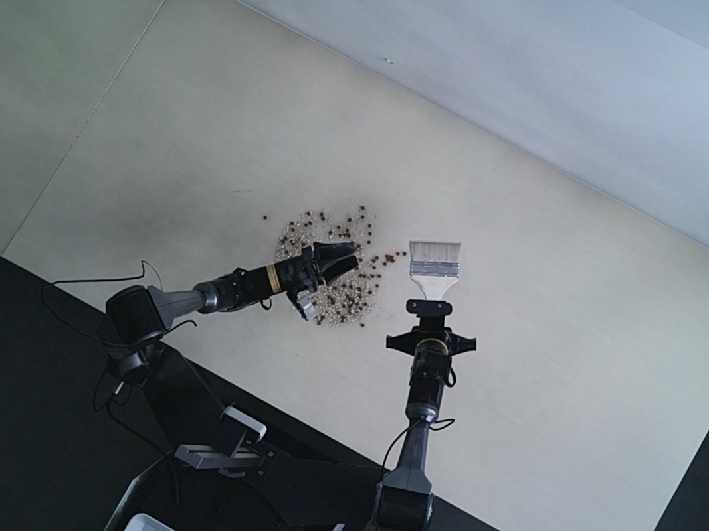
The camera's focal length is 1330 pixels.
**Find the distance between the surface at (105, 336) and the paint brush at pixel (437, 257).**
0.65 meters.

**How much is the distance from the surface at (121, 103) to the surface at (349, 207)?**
0.53 meters.

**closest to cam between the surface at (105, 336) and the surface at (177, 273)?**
The surface at (105, 336).

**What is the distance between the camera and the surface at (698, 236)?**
2.62 meters.

